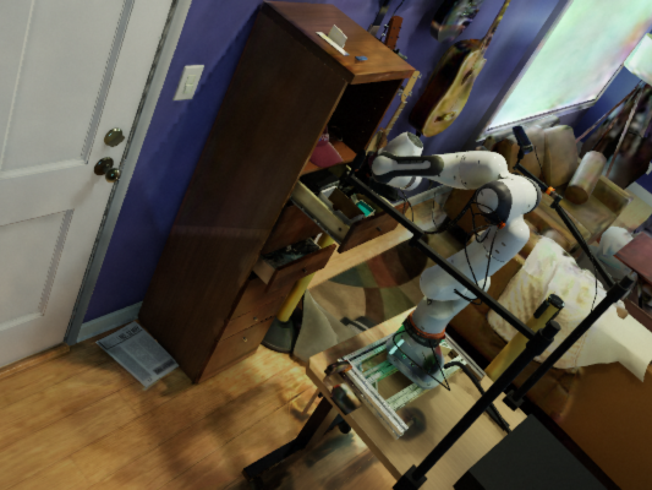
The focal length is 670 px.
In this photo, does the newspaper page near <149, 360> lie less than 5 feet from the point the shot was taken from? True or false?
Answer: False
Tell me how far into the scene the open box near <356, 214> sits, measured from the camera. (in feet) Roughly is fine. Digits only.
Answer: 7
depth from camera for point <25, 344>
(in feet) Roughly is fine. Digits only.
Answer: 8
